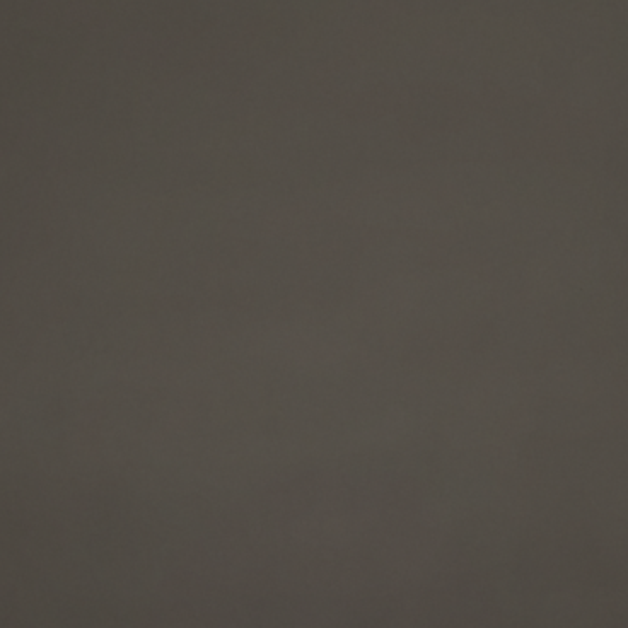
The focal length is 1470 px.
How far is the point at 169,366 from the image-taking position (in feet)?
1.03

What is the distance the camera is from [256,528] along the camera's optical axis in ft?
0.99

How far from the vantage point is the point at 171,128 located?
33.4cm

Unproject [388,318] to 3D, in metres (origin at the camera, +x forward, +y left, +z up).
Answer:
(0.319, -0.016, -0.001)

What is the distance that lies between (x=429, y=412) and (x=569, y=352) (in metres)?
0.03

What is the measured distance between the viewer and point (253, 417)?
31.0 centimetres

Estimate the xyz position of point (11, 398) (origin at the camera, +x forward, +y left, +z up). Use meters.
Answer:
(0.310, 0.062, -0.018)

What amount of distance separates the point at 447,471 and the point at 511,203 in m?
0.06

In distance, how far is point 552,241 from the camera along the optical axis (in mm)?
326

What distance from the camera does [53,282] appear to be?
32.0 centimetres

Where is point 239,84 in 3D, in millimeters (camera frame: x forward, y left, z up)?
(339, 16, 51)

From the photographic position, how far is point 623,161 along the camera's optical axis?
334mm

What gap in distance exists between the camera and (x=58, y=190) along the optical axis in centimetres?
32.8

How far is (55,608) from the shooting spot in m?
0.29
